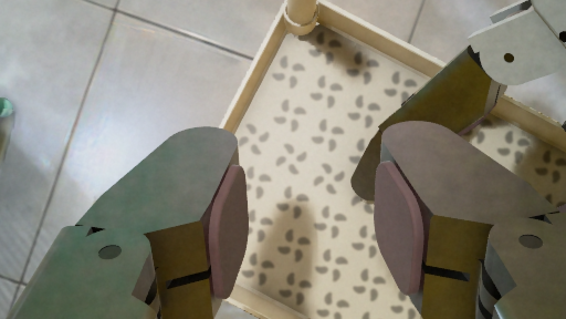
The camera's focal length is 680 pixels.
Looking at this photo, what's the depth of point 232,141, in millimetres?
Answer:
Approximately 190 millimeters.
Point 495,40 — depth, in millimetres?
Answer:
Close to 316 millimeters.
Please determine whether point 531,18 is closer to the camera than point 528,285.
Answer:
No
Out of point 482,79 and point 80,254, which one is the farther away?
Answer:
Point 482,79, by depth.
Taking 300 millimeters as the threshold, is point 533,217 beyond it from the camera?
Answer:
No
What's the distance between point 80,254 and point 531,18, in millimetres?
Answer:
233 millimeters or so.
